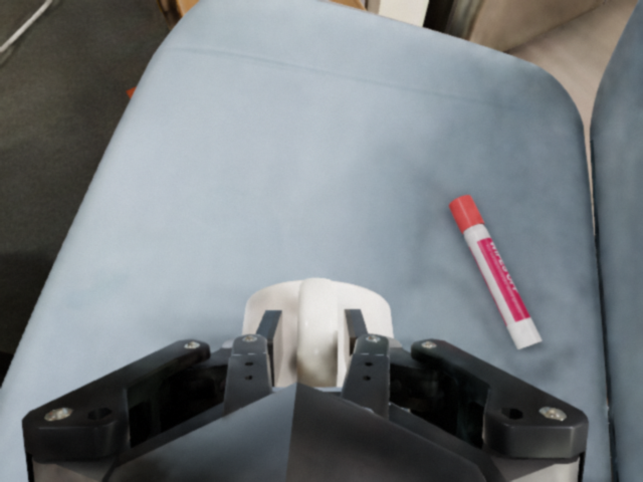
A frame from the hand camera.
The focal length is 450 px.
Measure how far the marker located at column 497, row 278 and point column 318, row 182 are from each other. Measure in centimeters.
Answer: 15.3
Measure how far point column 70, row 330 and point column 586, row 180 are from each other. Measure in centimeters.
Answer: 41.5
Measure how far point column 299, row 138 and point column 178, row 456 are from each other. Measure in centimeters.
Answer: 33.0
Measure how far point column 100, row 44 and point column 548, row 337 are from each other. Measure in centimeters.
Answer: 135.3
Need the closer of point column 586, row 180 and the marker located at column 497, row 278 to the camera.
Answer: marker located at column 497, row 278
